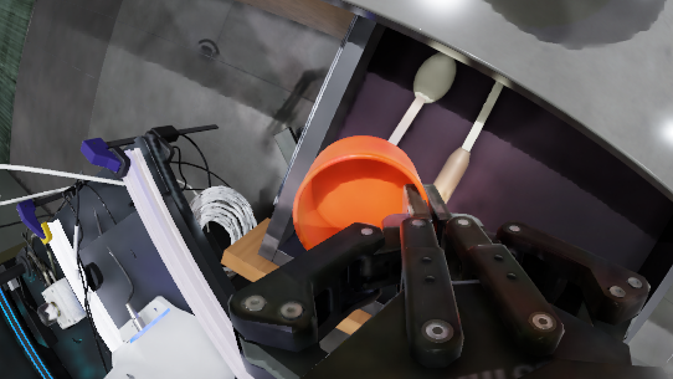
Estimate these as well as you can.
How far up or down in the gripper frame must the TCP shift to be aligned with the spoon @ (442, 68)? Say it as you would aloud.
Fifty millimetres up.
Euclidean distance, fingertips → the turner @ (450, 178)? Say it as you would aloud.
Two hundred millimetres.
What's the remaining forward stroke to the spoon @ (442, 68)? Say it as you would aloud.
Two hundred fourteen millimetres.
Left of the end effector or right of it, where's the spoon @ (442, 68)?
Right.
